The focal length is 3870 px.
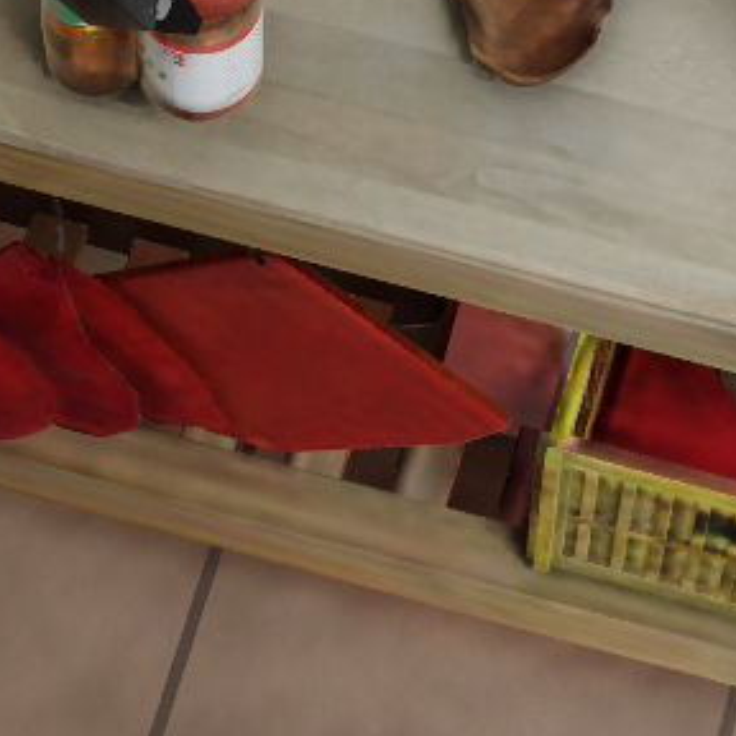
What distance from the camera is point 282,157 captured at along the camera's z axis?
171.1cm

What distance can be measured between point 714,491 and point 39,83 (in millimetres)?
493

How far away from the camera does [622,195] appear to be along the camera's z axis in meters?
1.703

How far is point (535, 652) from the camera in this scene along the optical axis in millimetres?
2590

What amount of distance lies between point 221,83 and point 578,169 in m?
0.170

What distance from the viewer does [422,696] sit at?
2.578 metres

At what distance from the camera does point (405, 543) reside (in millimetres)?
2221

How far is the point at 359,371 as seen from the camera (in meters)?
1.962

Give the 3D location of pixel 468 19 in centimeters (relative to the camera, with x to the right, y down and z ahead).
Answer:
(4.5, -15.5, 172.1)

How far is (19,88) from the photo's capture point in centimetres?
172.5

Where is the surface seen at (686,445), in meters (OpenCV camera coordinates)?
(0.172, 0.042, 2.085)

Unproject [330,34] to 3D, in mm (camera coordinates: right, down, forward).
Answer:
(-17, -149, 1735)

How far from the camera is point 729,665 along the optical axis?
2.218 metres

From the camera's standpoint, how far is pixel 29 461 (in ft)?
7.359

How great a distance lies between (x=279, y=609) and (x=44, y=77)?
926mm

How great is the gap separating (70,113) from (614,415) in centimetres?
47.7
